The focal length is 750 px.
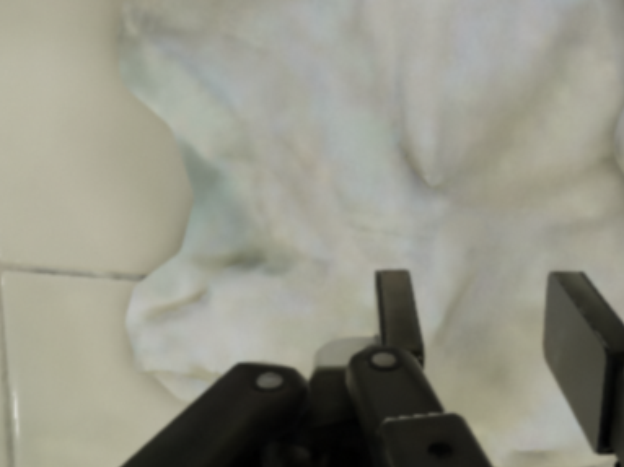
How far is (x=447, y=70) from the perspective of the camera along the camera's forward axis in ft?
0.710

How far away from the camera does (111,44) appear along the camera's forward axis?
23.6 cm

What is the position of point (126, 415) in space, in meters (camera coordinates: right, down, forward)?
(-0.069, 0.068, 0.289)

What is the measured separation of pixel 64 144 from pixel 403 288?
0.144 m

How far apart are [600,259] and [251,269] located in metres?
0.118

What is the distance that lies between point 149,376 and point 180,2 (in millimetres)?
135

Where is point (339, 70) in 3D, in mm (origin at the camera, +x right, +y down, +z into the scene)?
(8, -49, 226)

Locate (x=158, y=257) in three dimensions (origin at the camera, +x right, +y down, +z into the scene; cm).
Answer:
(-5.3, 0.8, 26.4)

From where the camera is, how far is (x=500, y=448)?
0.273 m

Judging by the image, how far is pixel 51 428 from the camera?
0.293 metres

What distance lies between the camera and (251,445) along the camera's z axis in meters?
0.108

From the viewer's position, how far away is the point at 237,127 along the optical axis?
0.788ft

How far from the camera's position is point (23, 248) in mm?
265

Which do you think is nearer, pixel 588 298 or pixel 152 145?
pixel 588 298

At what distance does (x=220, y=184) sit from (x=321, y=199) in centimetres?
3.5

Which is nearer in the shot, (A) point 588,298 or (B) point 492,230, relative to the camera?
(A) point 588,298

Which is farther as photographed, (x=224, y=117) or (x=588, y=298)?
(x=224, y=117)

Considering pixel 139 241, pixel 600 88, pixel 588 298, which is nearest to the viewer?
pixel 588 298

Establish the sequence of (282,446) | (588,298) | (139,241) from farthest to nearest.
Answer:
1. (139,241)
2. (588,298)
3. (282,446)

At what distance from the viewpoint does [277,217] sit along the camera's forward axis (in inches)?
9.68

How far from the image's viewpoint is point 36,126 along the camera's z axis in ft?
0.813

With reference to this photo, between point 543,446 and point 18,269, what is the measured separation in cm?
19.5

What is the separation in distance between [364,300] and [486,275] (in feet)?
0.137
